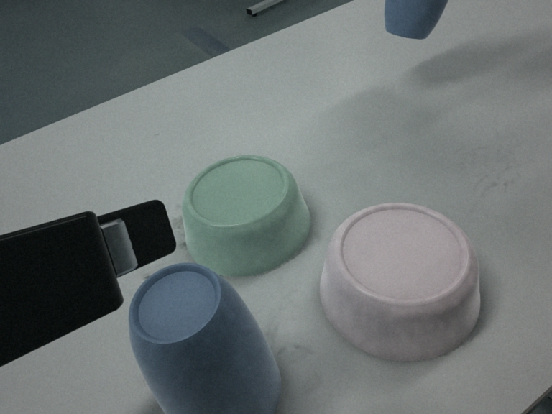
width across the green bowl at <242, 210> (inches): 4
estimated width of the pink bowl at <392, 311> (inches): 4
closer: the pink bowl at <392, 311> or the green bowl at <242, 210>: pink bowl
